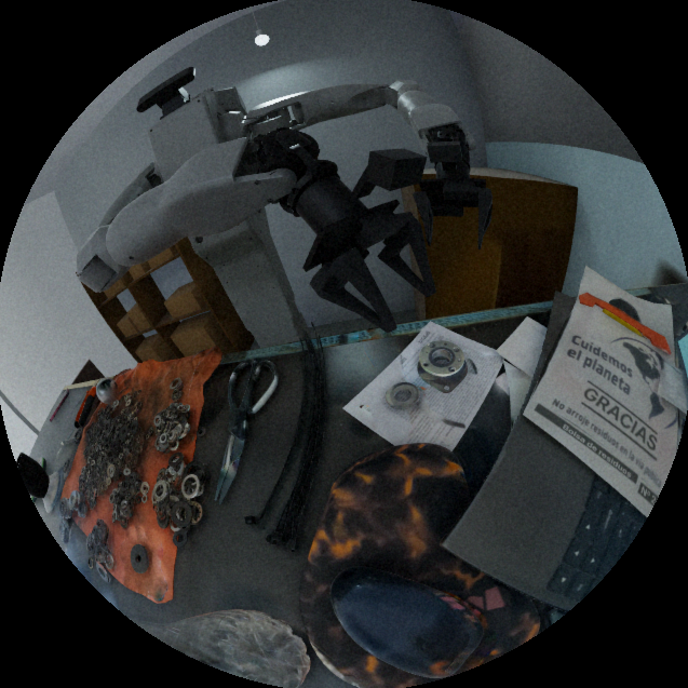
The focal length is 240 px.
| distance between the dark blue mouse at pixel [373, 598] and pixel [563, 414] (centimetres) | 18.2 |
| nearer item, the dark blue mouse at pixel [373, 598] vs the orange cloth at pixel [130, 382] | dark blue mouse |
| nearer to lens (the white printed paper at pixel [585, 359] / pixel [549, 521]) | pixel [549, 521] |
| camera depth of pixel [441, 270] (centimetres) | 111.8 |
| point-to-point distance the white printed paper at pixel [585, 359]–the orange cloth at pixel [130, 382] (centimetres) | 70.3 |
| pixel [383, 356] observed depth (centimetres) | 26.6 |
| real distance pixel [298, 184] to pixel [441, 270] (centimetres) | 109.4 |
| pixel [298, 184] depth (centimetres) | 19.1 |
